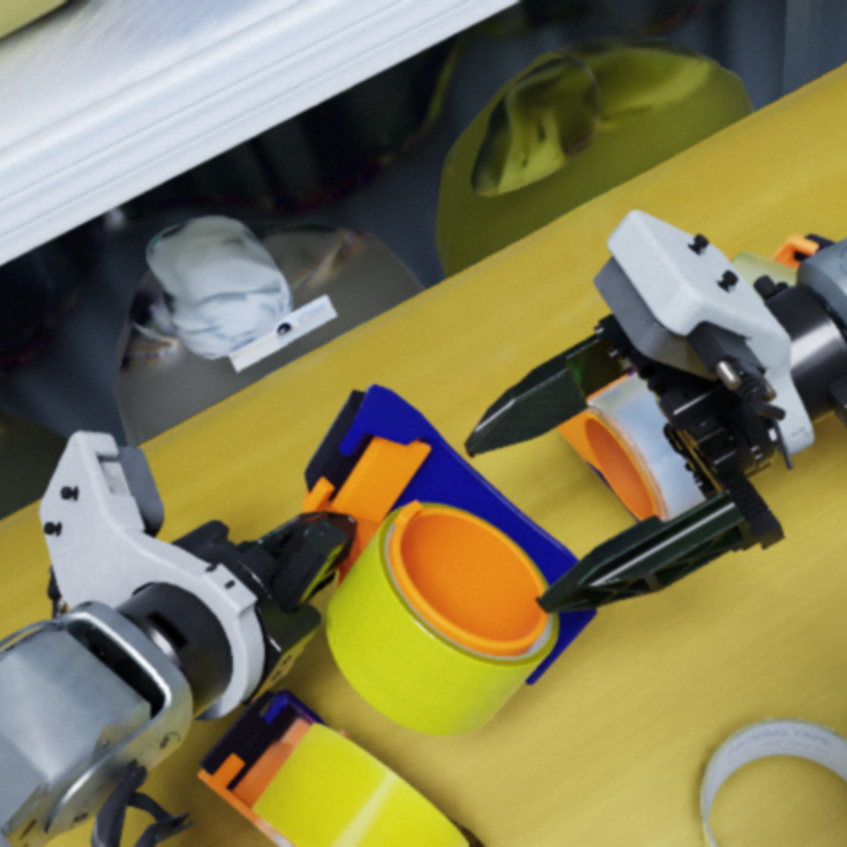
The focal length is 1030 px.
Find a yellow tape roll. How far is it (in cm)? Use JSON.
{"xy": [422, 667], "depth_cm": 38.7}
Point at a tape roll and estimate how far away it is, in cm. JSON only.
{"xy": [837, 747], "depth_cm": 46.9}
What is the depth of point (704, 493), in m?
0.397
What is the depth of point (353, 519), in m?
0.475
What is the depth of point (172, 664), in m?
0.341
